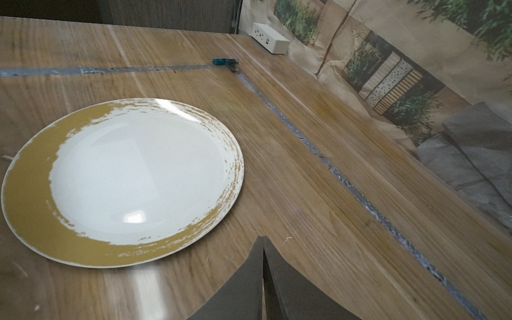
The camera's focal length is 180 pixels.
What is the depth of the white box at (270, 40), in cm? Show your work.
Actual span ≈ 15.5 cm
Opposite edges: (253, 27), (286, 52)
Apparent span = sqrt((286 - 253)^2 + (52 - 27)^2) = 41 px
Depth = focal length * actual span / apparent span = 180 * 15.5 / 41 = 68.0 cm
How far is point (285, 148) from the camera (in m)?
0.356
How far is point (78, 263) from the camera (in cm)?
16.1
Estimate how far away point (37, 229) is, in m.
0.172
